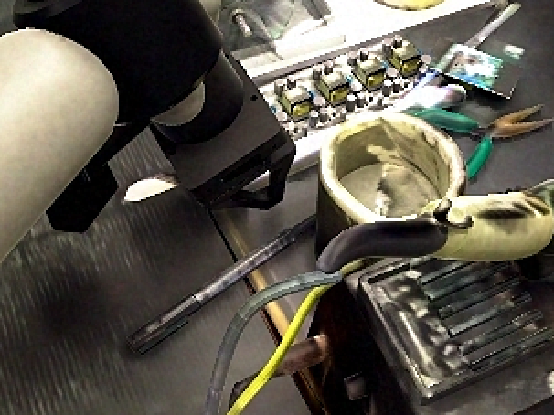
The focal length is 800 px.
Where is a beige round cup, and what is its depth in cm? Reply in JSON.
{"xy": [426, 156], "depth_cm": 51.4}
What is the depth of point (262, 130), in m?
0.462
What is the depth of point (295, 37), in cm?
64.7
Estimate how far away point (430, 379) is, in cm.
38.0
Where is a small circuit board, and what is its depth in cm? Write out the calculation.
Pixel: (500, 79)
Edges: (429, 54), (515, 85)
Size in pixels = √((515 − 429)² + (85 − 54)²) = 91 px
True size ≈ 7.4 cm
Depth = focal length × true size / size in pixels = 800 × 7.4 / 91 = 65.1 cm
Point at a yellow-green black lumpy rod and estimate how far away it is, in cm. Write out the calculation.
Pixel: (522, 234)
Edges: (431, 201), (437, 257)
Size in pixels = √((437 − 431)² + (257 − 201)²) = 56 px
True size ≈ 2.3 cm
Depth = focal length × true size / size in pixels = 800 × 2.3 / 56 = 32.9 cm
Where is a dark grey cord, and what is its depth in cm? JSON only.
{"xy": [277, 291], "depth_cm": 27.1}
